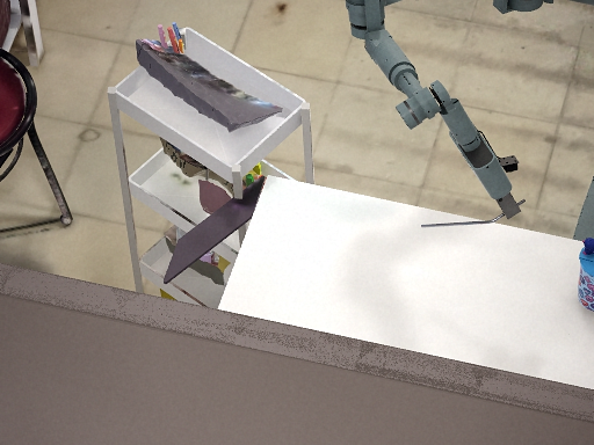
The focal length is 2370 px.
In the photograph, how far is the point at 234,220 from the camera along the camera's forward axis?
15.468 ft

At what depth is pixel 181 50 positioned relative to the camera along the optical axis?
4906mm

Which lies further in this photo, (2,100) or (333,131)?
(333,131)

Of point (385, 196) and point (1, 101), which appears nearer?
point (1, 101)

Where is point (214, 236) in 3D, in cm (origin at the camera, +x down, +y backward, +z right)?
(2.9, -469.1, -16.4)

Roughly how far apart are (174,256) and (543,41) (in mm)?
1991

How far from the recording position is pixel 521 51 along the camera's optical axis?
249.19 inches

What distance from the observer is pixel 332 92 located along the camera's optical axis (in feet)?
20.541

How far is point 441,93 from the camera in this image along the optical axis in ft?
13.934

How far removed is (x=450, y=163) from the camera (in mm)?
6097

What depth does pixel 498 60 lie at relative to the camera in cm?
631.1

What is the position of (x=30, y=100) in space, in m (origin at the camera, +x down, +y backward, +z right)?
(-0.293, -5.676, -0.637)

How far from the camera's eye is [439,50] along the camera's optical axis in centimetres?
634.1

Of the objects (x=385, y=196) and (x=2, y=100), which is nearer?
(x=2, y=100)

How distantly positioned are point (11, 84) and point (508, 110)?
1341 mm

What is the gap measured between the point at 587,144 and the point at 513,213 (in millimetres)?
1724

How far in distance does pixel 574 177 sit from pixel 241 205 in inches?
61.21

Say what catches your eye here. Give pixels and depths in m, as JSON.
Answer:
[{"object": "red chair", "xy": [9, 137], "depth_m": 5.610}]
